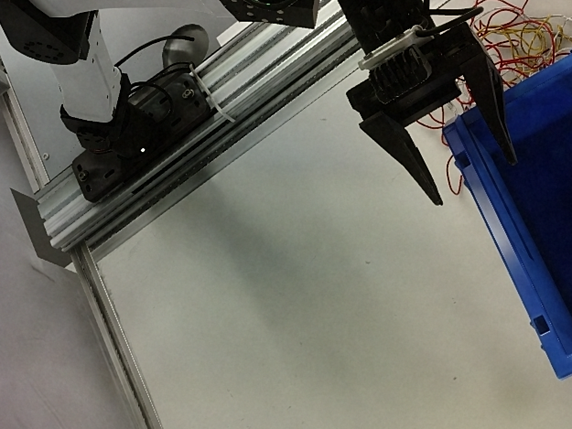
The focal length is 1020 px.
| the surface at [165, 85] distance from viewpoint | 1325 millimeters |
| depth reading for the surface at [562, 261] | 784 millimeters |
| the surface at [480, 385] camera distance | 1018 millimeters |
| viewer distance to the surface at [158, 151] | 1278 millimeters |
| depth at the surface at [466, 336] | 1041 millimeters |
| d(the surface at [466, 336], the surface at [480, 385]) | 53 millimeters |
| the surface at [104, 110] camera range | 1128 millimeters |
